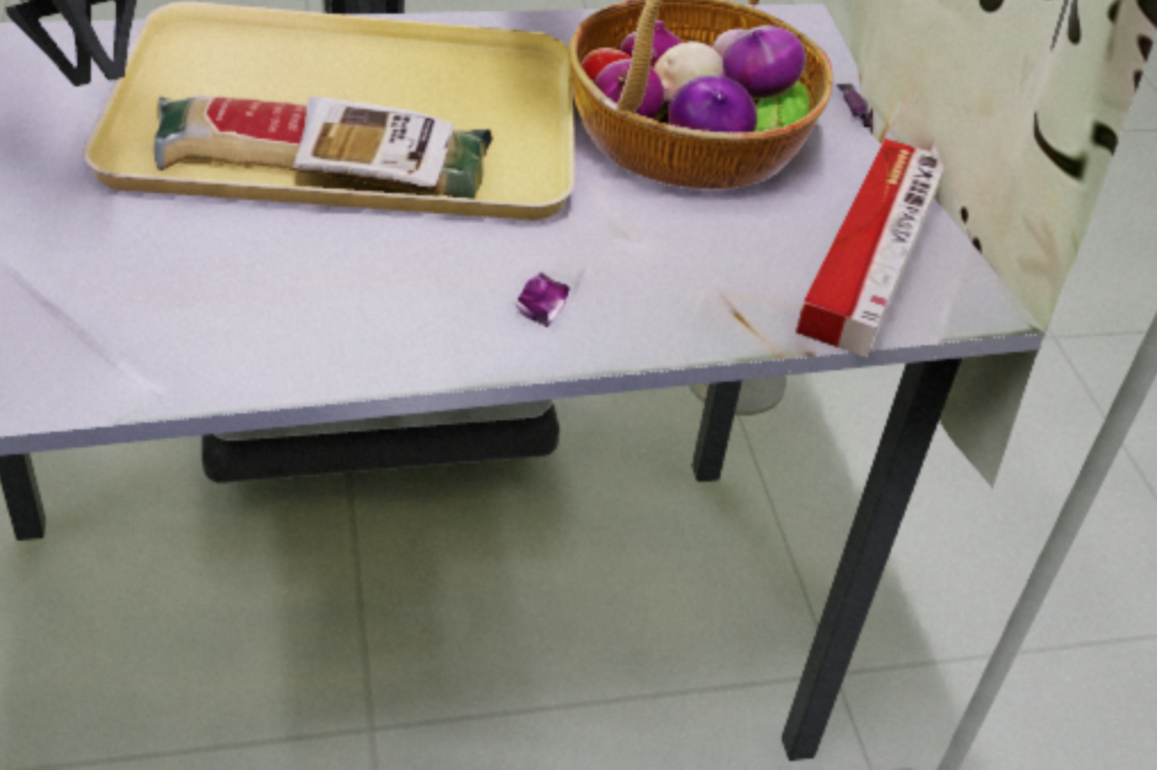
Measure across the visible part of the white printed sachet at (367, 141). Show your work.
True span ≈ 13.1 cm
Edge pixels: (302, 132), (445, 152)
Span in pixels = √((445 − 302)² + (152 − 132)²) = 144 px
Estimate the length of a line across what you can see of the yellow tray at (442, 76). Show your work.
True span ≈ 44.9 cm
Edge pixels: (109, 92), (572, 126)
Span in pixels = √((572 − 109)² + (126 − 92)²) = 464 px
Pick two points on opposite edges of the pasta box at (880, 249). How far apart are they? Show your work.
True span ≈ 6.6 cm
Edge pixels: (838, 231), (906, 261)
Span in pixels = √((906 − 838)² + (261 − 231)²) = 74 px
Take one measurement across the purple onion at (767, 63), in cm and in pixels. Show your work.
True span ≈ 7.2 cm
Edge pixels: (739, 34), (790, 86)
Span in pixels = √((790 − 739)² + (86 − 34)²) = 73 px
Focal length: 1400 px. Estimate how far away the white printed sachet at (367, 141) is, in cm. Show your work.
Depth = focal length × true span / span in pixels = 1400 × 13.1 / 144 = 127.4 cm
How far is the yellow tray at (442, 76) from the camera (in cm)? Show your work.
Depth = focal length × true span / span in pixels = 1400 × 44.9 / 464 = 135.5 cm
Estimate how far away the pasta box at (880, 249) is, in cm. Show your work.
Depth = focal length × true span / span in pixels = 1400 × 6.6 / 74 = 124.9 cm
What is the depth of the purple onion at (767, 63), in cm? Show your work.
Depth = focal length × true span / span in pixels = 1400 × 7.2 / 73 = 138.1 cm
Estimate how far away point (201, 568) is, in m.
1.86
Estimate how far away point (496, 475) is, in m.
2.03
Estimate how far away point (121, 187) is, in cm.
125.2
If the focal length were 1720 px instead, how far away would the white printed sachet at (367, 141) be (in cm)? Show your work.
Depth = focal length × true span / span in pixels = 1720 × 13.1 / 144 = 156.5 cm
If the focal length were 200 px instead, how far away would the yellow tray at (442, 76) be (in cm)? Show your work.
Depth = focal length × true span / span in pixels = 200 × 44.9 / 464 = 19.4 cm
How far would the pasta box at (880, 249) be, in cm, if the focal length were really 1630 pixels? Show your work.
Depth = focal length × true span / span in pixels = 1630 × 6.6 / 74 = 145.4 cm
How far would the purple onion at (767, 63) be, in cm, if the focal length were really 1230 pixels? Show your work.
Depth = focal length × true span / span in pixels = 1230 × 7.2 / 73 = 121.3 cm
